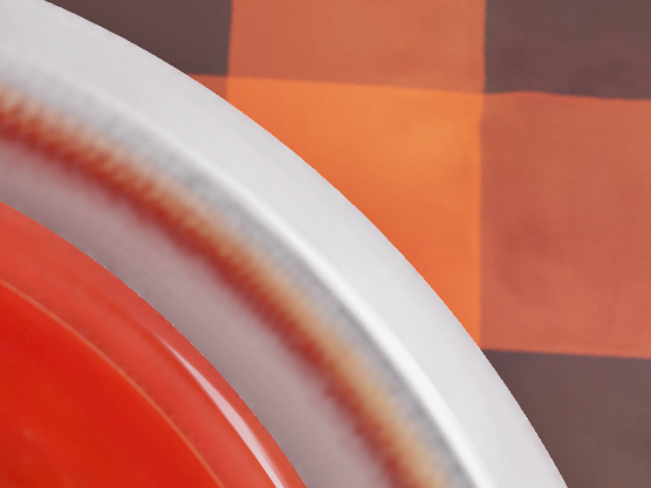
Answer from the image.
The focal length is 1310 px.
From the viewpoint of this photo, the surface at (x=139, y=334) is 0.127m away.
The distance from the camera to the surface at (x=362, y=390) comes out to 0.124m.
The surface at (x=433, y=91) is at a depth of 0.210m.
